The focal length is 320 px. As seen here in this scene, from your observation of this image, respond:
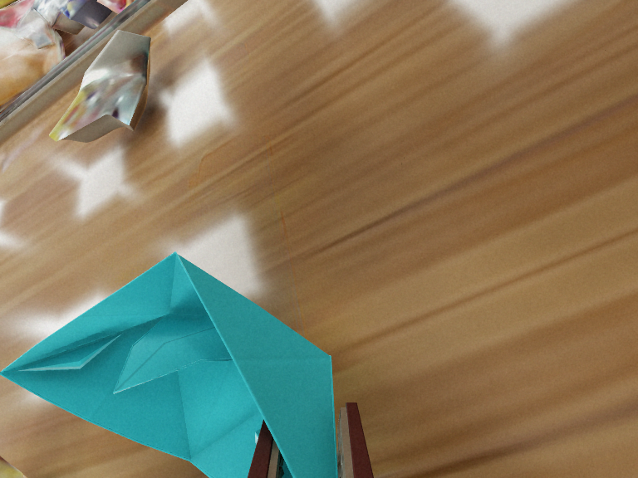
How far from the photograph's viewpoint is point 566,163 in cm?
17.3

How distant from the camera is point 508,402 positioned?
5.71 inches

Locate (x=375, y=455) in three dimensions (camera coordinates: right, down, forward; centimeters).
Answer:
(2.8, 10.6, 15.9)

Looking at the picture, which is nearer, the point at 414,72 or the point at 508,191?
the point at 508,191

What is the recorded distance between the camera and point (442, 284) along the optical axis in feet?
0.577

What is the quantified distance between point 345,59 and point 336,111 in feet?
0.186

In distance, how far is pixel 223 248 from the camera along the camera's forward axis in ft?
0.832

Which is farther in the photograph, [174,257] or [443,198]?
[443,198]

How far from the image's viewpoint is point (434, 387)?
0.522 feet

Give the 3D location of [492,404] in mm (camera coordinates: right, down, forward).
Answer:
(79, 76, 147)

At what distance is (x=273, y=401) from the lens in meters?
0.099

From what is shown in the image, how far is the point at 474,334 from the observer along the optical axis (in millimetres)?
161

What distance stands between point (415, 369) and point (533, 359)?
0.174 ft

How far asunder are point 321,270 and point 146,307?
4.00 inches

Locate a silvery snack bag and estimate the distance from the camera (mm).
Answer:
(110, 90), 358 mm

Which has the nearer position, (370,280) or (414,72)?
(370,280)

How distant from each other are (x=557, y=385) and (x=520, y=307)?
35mm

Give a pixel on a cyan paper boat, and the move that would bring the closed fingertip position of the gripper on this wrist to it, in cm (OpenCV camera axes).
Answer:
[154,332], offset (-7.6, -1.9, 4.8)

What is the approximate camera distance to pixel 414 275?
184 mm
